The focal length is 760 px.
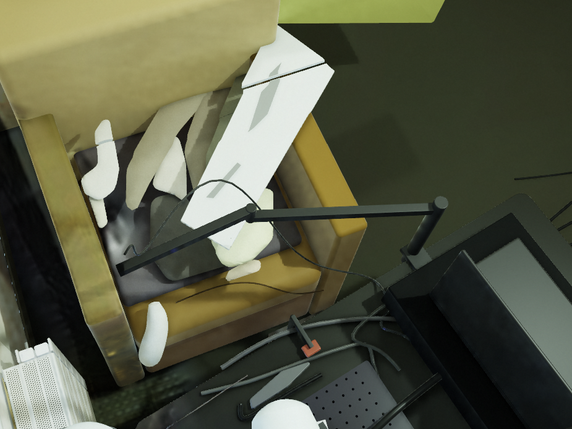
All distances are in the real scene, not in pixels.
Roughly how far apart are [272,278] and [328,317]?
37.0 cm

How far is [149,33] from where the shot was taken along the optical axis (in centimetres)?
181.0

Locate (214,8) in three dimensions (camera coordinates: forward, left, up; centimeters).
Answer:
(182.5, 17.3, 49.7)

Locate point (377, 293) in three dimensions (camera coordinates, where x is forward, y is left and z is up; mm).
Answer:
(1724, -208, -179)

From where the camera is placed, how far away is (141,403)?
231.5 centimetres

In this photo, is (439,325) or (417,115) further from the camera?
(417,115)

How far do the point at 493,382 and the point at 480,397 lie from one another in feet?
0.137

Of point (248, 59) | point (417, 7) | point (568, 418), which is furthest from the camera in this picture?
point (417, 7)

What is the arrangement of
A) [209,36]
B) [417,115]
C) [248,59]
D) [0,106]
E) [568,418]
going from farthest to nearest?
[417,115], [0,106], [248,59], [209,36], [568,418]

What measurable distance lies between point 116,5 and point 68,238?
1.828ft

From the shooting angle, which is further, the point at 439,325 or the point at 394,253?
the point at 394,253

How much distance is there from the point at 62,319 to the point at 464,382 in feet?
4.489

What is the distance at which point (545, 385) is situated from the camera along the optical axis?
1.370 metres

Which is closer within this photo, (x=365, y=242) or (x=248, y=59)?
(x=248, y=59)

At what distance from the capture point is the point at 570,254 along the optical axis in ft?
5.903

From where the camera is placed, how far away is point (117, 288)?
2019mm

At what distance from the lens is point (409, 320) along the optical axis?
5.319 feet

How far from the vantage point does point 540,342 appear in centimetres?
158.6

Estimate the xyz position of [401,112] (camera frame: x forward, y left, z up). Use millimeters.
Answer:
(2825, -430, 380)

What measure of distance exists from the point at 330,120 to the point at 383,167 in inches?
10.49

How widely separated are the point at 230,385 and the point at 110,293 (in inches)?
14.34

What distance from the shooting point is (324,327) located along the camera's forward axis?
66.19 inches

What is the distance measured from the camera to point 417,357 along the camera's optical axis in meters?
1.668
